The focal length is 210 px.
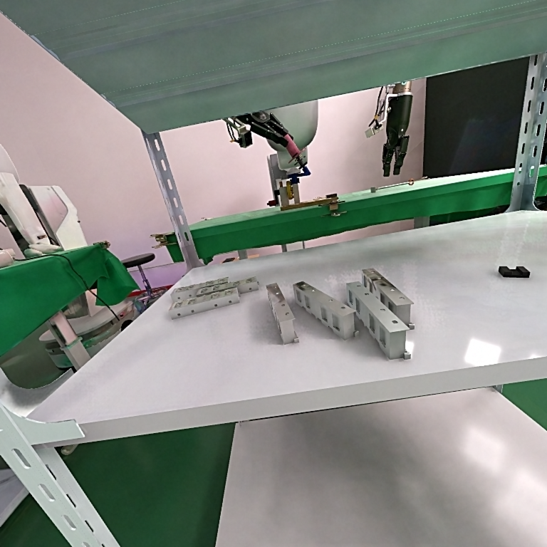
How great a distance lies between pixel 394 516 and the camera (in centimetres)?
52.9

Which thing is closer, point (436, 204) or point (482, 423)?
point (436, 204)

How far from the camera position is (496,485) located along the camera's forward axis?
54.9cm

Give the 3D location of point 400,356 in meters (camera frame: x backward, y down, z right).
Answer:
(-0.193, 0.076, 0.117)

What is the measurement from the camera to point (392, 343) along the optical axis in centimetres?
18.9

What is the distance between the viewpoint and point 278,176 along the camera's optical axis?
5.485 feet

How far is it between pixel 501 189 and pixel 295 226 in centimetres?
60.1

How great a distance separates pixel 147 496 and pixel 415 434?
36.75 inches

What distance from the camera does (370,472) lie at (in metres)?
0.62

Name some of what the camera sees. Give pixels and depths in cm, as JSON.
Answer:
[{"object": "grey metal bracket", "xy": [381, 327], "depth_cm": 20.4}]

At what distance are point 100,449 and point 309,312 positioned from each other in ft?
4.08

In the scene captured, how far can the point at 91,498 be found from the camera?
2.477ft

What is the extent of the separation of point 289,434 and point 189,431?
0.46 meters

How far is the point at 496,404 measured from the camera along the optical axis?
29.02 inches

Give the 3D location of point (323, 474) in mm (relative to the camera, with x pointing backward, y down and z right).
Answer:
(-634, 605, 149)

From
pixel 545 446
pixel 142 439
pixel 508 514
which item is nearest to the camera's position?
pixel 508 514

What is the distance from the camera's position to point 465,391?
2.625 ft

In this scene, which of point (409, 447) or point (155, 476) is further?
point (155, 476)
